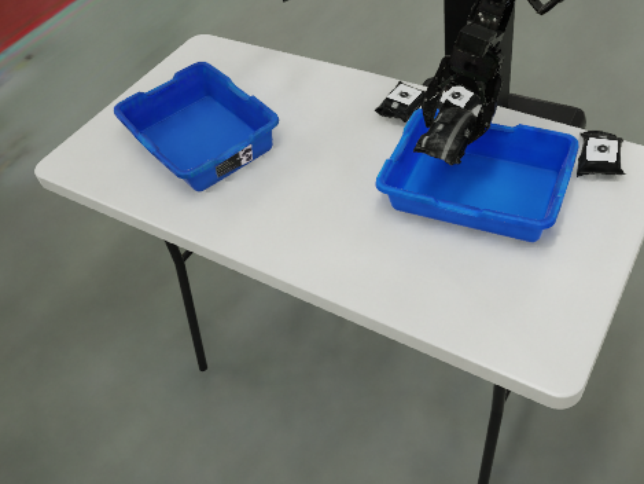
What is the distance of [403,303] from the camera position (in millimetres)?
1105

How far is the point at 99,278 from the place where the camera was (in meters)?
2.29

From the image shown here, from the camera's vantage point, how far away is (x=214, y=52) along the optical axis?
1685mm

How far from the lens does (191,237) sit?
4.190 ft

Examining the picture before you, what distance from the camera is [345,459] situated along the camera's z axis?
1.74 meters

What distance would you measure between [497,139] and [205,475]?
1146 mm

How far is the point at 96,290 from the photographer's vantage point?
2254mm

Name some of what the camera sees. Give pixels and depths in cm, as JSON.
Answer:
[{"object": "black packet", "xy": [444, 136], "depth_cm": 112.4}, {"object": "blue bin", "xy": [183, 125], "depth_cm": 150.2}]

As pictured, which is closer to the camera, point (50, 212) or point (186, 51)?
point (186, 51)

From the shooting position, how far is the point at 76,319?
2.19 metres

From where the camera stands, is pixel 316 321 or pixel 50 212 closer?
pixel 316 321

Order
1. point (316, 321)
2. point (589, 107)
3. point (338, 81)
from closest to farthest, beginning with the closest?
point (338, 81), point (316, 321), point (589, 107)

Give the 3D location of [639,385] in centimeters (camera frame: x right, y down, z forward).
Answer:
(84.2, 38.2, 174.3)

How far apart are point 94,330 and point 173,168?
104.1cm

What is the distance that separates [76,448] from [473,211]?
1349mm

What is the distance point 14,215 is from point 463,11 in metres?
1.80

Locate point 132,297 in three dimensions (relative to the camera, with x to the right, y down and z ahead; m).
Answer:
(-0.609, 0.178, 2.211)

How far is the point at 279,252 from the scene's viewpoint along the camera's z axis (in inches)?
47.99
